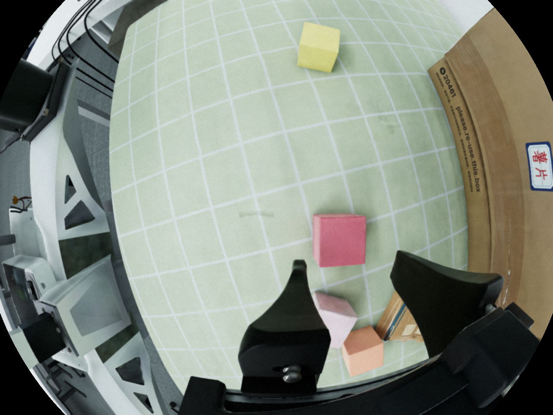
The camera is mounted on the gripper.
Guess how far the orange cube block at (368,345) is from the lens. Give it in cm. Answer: 14.2 centimetres
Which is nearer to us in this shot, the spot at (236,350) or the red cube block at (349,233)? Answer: The red cube block at (349,233)
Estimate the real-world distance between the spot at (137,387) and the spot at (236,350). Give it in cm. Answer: 29.3 centimetres
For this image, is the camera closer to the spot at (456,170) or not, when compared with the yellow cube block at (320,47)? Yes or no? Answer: No
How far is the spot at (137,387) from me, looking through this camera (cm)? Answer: 21.1 centimetres
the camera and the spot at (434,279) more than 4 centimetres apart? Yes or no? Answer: Yes
